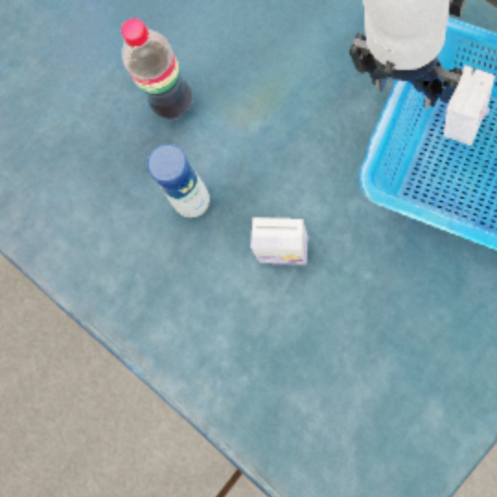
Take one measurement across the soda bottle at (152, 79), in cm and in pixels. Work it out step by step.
Actual size ≈ 5.8 cm
Edges: (138, 87), (178, 67)
Size in pixels = √((178 − 138)² + (87 − 67)²) = 45 px
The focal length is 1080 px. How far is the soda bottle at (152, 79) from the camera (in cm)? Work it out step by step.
Depth = focal length × actual size ÷ size in pixels = 1080 × 5.8 ÷ 45 = 139.2 cm
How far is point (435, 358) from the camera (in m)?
1.392
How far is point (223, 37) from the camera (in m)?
1.542
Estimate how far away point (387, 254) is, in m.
1.434
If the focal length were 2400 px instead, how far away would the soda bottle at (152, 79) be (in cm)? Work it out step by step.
Depth = focal length × actual size ÷ size in pixels = 2400 × 5.8 ÷ 45 = 309.3 cm
